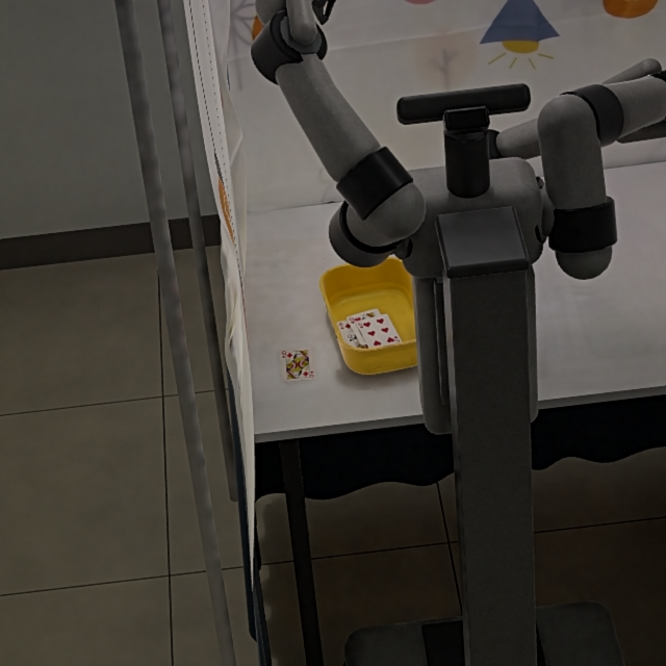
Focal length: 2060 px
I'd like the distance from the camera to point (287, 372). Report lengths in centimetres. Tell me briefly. I'd estimate 330 centimeters.
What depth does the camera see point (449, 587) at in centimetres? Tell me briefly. Somewhere near 393 centimeters.
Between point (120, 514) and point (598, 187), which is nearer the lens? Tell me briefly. Pretty sure it's point (598, 187).
